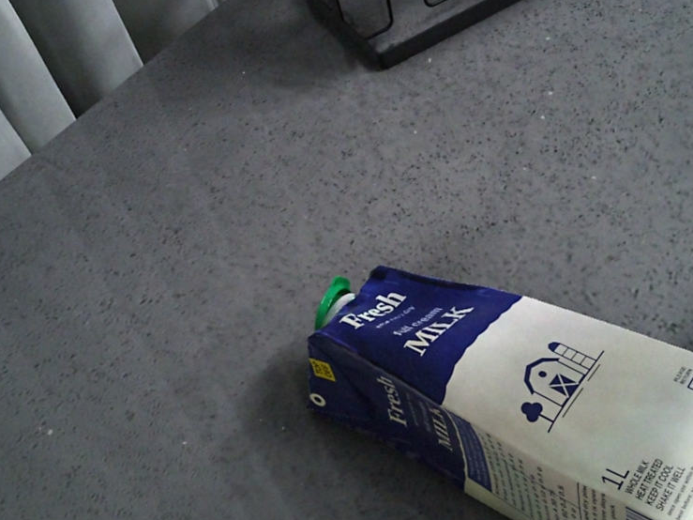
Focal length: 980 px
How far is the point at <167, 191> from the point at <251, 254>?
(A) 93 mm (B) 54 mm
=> (A)
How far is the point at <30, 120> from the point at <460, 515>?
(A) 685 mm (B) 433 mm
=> (B)
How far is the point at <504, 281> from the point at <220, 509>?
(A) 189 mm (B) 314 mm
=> (A)
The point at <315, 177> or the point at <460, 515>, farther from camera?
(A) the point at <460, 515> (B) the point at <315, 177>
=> (B)
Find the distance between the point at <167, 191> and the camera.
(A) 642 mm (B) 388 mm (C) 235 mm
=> (A)
